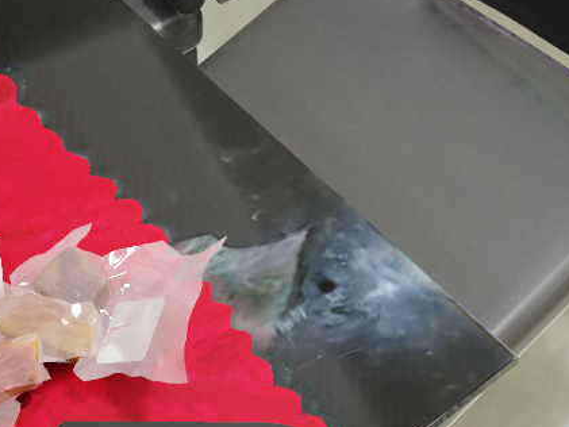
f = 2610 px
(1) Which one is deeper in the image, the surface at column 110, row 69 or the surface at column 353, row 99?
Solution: The surface at column 353, row 99
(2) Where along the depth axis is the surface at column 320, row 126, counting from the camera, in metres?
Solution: 2.45 meters
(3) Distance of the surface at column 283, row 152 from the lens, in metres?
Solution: 2.06 meters
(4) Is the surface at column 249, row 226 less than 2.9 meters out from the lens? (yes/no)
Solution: Yes
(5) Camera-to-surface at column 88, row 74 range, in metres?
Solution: 2.11 meters
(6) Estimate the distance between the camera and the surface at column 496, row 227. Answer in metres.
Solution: 2.38 meters
